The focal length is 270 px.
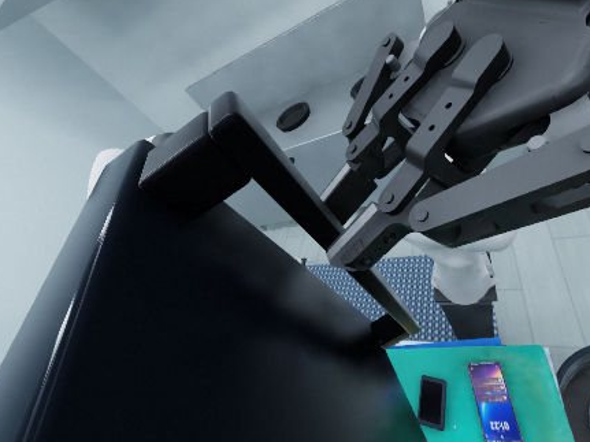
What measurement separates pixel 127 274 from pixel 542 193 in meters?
0.111

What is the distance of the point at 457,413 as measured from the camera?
1.831ft

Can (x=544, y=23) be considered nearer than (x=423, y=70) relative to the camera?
Yes

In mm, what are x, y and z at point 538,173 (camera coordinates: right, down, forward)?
(67, -13, 62)

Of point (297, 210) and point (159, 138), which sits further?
point (159, 138)

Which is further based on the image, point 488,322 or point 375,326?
point 488,322

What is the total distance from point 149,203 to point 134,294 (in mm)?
36

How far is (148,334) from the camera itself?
6.8cm

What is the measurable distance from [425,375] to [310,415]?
2.373ft

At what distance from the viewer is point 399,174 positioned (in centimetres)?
10.5

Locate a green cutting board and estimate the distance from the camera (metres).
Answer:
[533,397], 0.490 metres

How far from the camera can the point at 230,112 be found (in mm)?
88

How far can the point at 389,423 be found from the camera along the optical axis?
0.150 meters

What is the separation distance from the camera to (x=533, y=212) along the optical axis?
0.234ft

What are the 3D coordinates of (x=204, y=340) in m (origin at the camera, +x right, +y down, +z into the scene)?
(-0.023, 0.034, 0.079)

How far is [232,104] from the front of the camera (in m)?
0.092

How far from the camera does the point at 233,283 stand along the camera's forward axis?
107 millimetres

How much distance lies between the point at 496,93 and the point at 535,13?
0.028m

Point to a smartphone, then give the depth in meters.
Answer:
(482, 382), 0.552 meters
